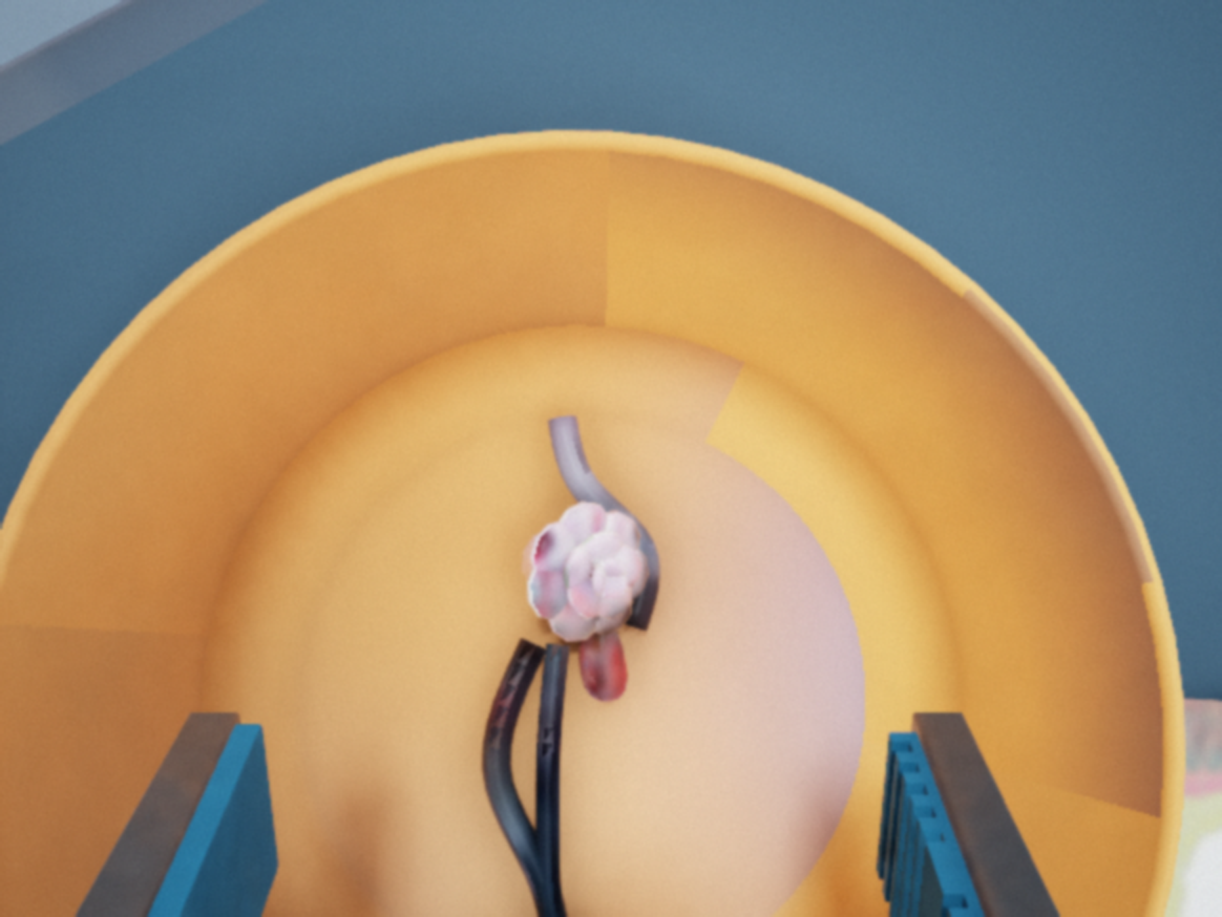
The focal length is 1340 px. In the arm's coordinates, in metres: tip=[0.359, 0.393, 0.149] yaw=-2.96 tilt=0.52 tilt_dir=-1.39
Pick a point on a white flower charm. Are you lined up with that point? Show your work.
White flower charm: at (590, 585)
Spot straight below the gripper: (589, 735)
Gap right in the picture ≈ 0.001 m
Gap up in the picture ≈ 0.027 m
Picture right, in the arm's axes = (cos(yaw), sin(yaw)) = (cos(-2.96), sin(-2.96)) = (-0.984, -0.181)
Picture up, in the arm's axes = (-sin(yaw), cos(yaw)) = (0.181, -0.984)
Move = gap right × picture right + gap up × picture up = 0.001 × (-0.984, -0.181) + 0.027 × (0.181, -0.984) = (0.004, -0.027) m
New position = tip + move = (0.359, 0.393) + (0.004, -0.027) = (0.363, 0.366) m
Length of the move = √(0.004² + (-0.027)²) = 0.027 m
Lined up (within 0.02 m)? 0.027 ≥ 0.02, so no
